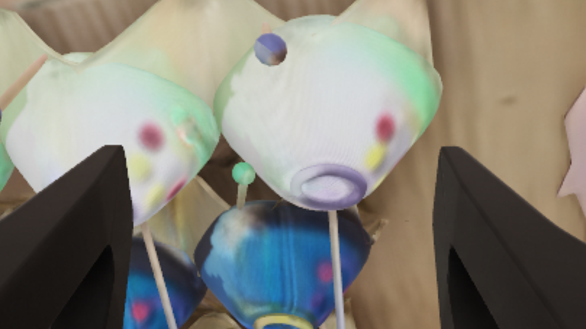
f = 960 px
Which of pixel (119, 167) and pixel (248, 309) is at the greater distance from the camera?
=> Pixel (248, 309).
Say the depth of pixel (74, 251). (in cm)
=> 10.7cm.
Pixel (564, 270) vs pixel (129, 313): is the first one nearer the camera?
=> Yes.
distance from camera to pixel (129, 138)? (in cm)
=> 19.4cm.
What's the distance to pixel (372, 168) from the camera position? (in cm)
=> 19.0cm.
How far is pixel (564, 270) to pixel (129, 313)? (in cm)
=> 17.7cm.
